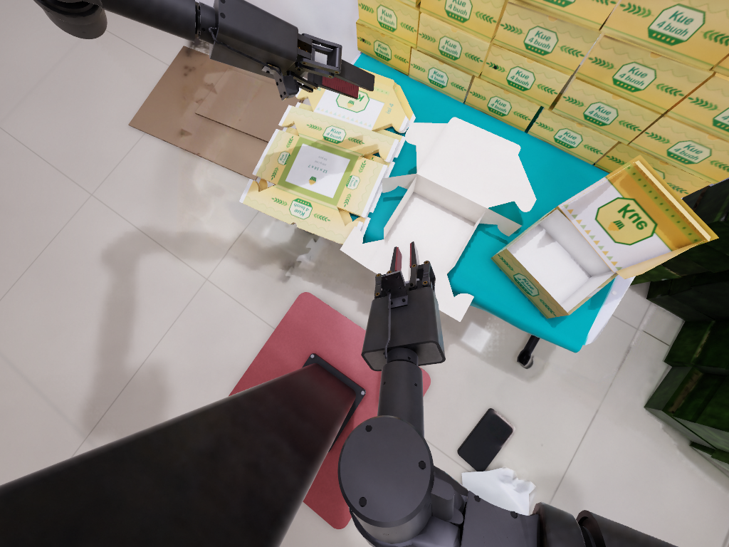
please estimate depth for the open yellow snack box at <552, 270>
about 20.7 inches
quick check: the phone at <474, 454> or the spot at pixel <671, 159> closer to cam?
the spot at pixel <671, 159>
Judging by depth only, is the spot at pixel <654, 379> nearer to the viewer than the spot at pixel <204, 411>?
no
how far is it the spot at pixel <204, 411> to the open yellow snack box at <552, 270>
about 23.4 inches
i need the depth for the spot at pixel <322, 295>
about 35.6 inches
